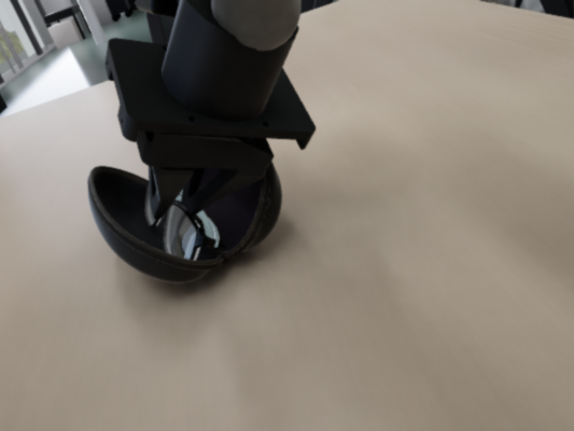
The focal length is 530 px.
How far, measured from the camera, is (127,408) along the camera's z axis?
248mm

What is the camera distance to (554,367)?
0.675 ft

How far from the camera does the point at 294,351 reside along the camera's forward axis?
251mm

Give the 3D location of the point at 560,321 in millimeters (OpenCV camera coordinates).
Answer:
(112, 43, 224)

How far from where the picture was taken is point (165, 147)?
0.254 metres

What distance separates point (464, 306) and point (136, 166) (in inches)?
15.36

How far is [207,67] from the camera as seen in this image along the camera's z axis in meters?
0.242

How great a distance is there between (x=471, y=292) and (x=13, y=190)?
529mm

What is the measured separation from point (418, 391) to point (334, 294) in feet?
0.251

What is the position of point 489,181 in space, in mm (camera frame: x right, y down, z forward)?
(123, -21, 330)

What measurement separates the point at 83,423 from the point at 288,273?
13.0 cm

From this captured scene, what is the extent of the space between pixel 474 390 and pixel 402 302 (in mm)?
61

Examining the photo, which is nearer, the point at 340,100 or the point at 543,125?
the point at 543,125

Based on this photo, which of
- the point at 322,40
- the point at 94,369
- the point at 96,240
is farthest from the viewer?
the point at 322,40

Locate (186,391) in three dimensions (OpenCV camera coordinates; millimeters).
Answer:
(-47, 82, 247)

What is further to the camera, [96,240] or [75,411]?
[96,240]

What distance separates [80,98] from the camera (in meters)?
0.957

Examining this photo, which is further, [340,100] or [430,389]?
[340,100]

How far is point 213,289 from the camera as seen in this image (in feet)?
1.028

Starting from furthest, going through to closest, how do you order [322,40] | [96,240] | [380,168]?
1. [322,40]
2. [96,240]
3. [380,168]

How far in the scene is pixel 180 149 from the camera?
0.260 metres

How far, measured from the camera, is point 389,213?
0.330 metres

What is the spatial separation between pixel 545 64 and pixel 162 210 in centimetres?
35.1
